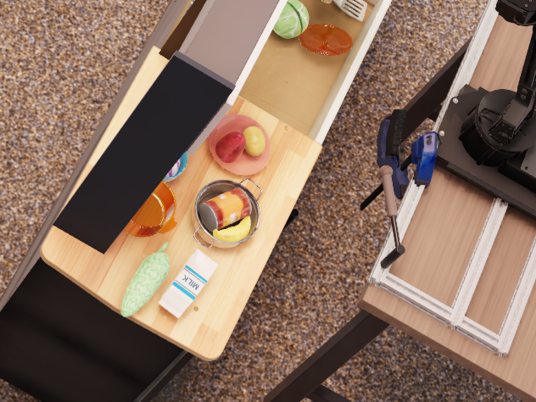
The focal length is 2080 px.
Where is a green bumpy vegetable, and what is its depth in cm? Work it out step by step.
Pixel: (134, 293)
Edges: (123, 316), (164, 252)
Size in pixels = √((164 − 123)² + (316 − 252)²) = 76 px
Real size ≈ 10.6 cm
Depth = focal length × real size ÷ size in pixels = 2080 × 10.6 ÷ 76 = 290.1 cm
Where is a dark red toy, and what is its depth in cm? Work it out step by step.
Pixel: (228, 144)
Edges: (219, 158), (243, 134)
Size in pixels = √((243 − 219)² + (158 − 134)²) = 34 px
Real size ≈ 5.1 cm
Depth = focal length × real size ÷ size in pixels = 2080 × 5.1 ÷ 34 = 312.0 cm
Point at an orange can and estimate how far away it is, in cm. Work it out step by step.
Pixel: (232, 209)
Edges: (202, 220), (249, 198)
Size in pixels = √((249 − 202)² + (220 − 198)²) = 52 px
Real size ≈ 7.4 cm
Depth = focal length × real size ÷ size in pixels = 2080 × 7.4 ÷ 52 = 296.0 cm
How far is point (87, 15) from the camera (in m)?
3.65
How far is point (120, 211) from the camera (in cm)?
276.8
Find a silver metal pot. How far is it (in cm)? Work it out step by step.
Pixel: (211, 188)
Edges: (192, 212), (260, 212)
Size in pixels = 260 − 192 = 68 px
Real size ≈ 9.8 cm
Depth = focal length × real size ÷ size in pixels = 2080 × 9.8 ÷ 68 = 299.8 cm
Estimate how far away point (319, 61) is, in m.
3.26
